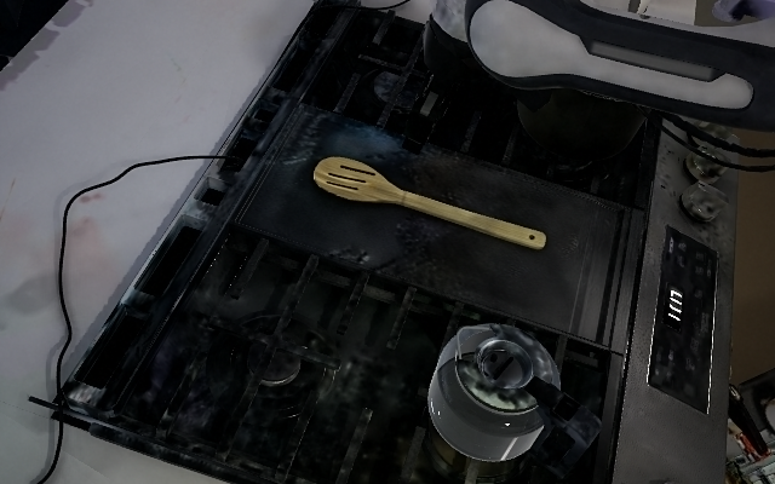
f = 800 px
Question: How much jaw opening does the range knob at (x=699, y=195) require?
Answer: 0.052 meters

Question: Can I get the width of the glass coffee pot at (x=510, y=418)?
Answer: 0.157 meters

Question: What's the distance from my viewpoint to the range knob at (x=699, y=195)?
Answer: 1.060 meters

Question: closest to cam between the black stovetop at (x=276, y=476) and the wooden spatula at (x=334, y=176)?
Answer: the black stovetop

